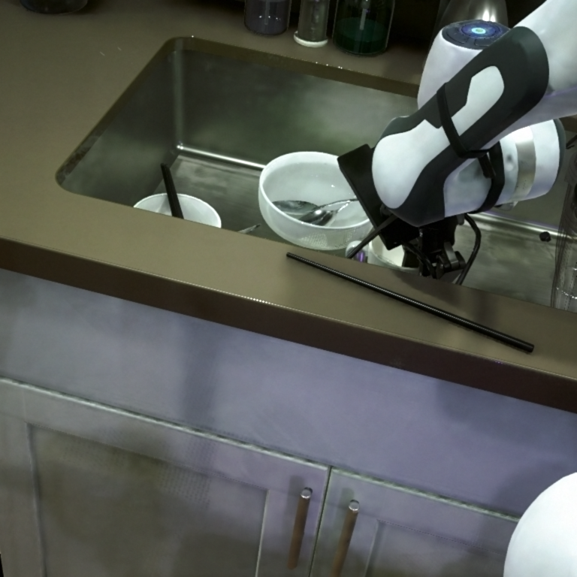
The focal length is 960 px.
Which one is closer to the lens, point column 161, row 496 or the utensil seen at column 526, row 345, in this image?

the utensil seen at column 526, row 345

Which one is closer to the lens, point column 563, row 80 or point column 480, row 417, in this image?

point column 563, row 80

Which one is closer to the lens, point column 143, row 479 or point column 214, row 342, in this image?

point column 214, row 342

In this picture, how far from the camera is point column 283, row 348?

929 mm

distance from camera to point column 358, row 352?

894 mm

